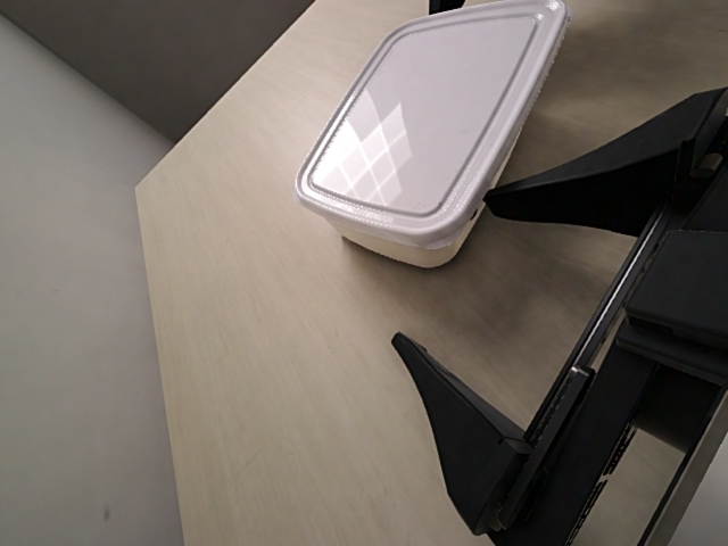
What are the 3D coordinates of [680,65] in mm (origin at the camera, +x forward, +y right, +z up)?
(152, 222, 146)

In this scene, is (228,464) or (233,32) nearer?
(228,464)

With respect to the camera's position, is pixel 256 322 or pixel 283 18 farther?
pixel 283 18

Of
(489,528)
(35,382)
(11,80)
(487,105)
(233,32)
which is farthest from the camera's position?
(233,32)

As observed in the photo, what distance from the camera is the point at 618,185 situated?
0.282 ft

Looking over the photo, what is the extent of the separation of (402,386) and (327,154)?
179 mm

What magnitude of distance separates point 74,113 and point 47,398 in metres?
0.682

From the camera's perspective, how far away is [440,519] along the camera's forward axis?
121mm

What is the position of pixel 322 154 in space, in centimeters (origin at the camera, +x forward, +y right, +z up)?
(16.9, -3.2, 9.3)

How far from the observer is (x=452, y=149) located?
126mm

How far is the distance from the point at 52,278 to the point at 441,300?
394 mm

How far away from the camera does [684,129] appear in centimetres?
6.8

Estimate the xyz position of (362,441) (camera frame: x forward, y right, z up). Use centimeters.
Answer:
(14.8, -0.1, -11.6)

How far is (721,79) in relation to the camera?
140mm

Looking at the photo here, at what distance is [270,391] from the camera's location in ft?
0.610

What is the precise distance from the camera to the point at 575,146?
160 millimetres

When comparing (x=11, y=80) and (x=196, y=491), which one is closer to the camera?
(x=196, y=491)

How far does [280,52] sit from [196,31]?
70.7 centimetres

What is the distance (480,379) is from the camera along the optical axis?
135 millimetres

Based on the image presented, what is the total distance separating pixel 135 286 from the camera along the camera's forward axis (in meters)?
0.298

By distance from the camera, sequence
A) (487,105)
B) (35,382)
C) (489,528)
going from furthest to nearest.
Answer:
1. (35,382)
2. (487,105)
3. (489,528)

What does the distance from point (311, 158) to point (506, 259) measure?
6.46 inches

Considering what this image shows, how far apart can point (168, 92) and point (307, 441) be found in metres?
1.249
